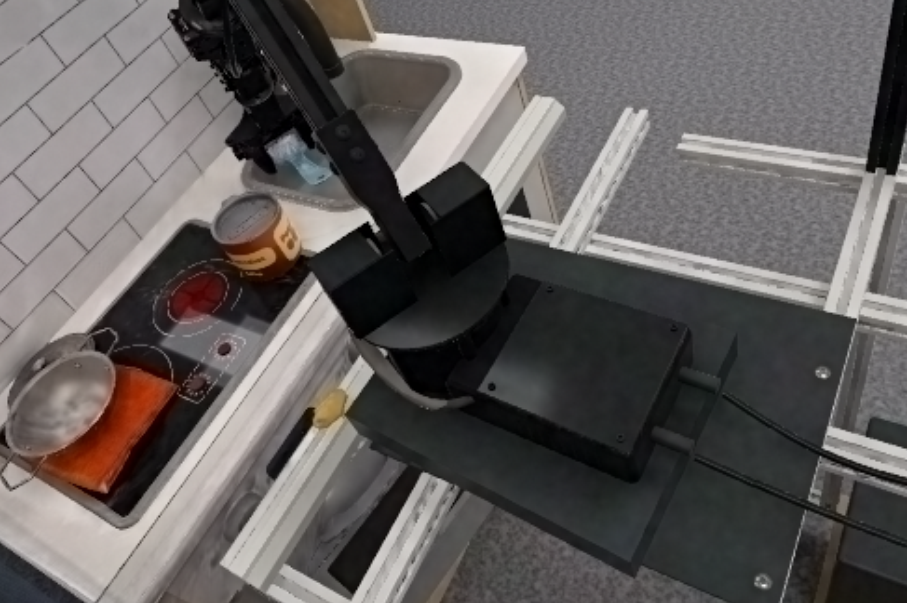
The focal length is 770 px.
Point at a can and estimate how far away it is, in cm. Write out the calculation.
Pixel: (272, 254)
Edges: (236, 266), (295, 230)
Span in pixels = √((295 - 236)² + (266 - 230)²) = 69 px
Real span ≈ 6.3 cm
Distance from the camera = focal length × real span / span in pixels = 770 × 6.3 / 69 = 70.3 cm
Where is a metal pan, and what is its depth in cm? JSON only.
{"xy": [49, 410], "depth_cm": 66.3}
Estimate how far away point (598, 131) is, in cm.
169.5
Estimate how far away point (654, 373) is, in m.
0.42
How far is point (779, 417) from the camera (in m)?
0.45
